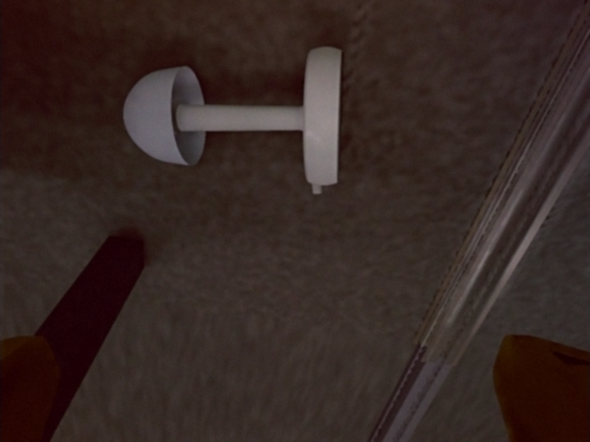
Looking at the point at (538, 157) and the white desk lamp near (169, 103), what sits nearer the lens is the white desk lamp near (169, 103).
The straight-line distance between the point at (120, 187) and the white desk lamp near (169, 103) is 0.170 metres.
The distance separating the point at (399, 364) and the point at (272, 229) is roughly 0.298 metres.
